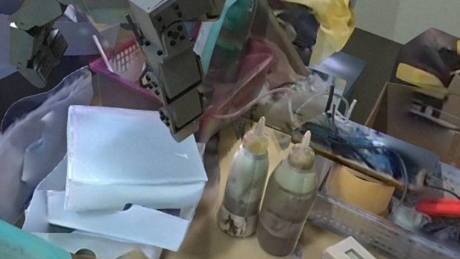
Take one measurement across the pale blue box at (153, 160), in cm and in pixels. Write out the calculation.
True size ≈ 12.7 cm
Opposite edges: (68, 157), (202, 162)
Size in pixels = √((202 - 68)² + (162 - 157)²) = 134 px
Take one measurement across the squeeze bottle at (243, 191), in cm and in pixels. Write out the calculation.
True size ≈ 4.2 cm
Opposite edges: (225, 188), (262, 195)
Size in pixels = √((262 - 225)² + (195 - 188)²) = 38 px
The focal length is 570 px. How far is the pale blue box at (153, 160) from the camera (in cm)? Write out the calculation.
Depth = focal length × true size / size in pixels = 570 × 12.7 / 134 = 54.0 cm
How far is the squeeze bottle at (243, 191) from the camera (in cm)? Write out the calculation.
Depth = focal length × true size / size in pixels = 570 × 4.2 / 38 = 63.0 cm
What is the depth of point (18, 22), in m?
0.46
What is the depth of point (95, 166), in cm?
52.3
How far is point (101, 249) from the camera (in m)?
0.58
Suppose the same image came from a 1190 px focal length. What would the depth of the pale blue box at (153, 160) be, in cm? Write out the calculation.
Depth = focal length × true size / size in pixels = 1190 × 12.7 / 134 = 112.8 cm
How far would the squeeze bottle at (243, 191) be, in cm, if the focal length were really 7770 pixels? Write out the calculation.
Depth = focal length × true size / size in pixels = 7770 × 4.2 / 38 = 858.8 cm
